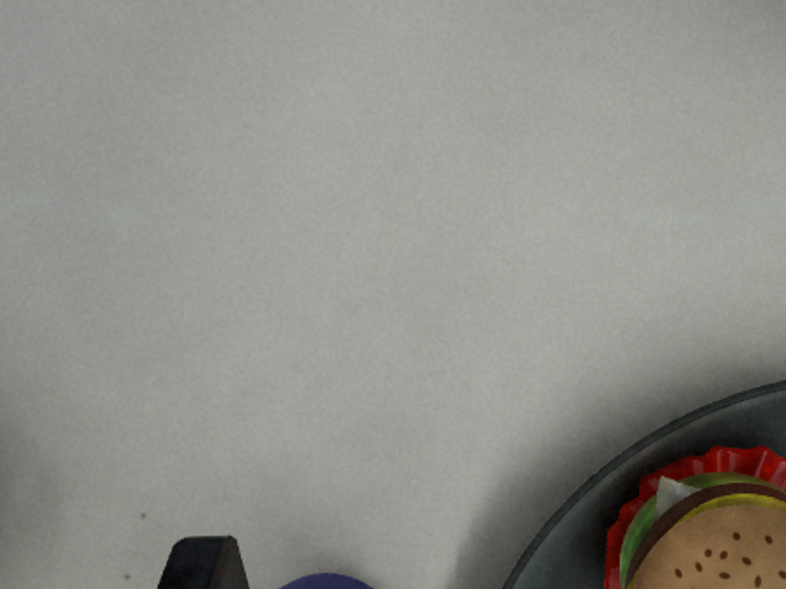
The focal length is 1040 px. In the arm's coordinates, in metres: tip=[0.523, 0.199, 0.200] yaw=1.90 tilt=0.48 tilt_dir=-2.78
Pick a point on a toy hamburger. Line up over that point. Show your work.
Toy hamburger: at (712, 573)
Where the gripper would land: (562, 321)
Gap right in the image ≈ 0.042 m
Gap up in the image ≈ -0.059 m
Image right, in the arm's axes = (cos(yaw), sin(yaw)) = (cos(1.90), sin(1.90)) = (-0.323, 0.946)
Image up, in the arm's axes = (-sin(yaw), cos(yaw)) = (-0.946, -0.323)
Move = gap right × image right + gap up × image up = 0.042 × (-0.323, 0.946) + (-0.059) × (-0.946, -0.323) = (0.042, 0.059) m
Target = tip + move = (0.523, 0.199) + (0.042, 0.059) = (0.565, 0.258) m
Length of the move = √(0.042² + 0.059²) = 0.072 m
Already lined up (within 0.02 m)? 0.072 ≥ 0.02, so no
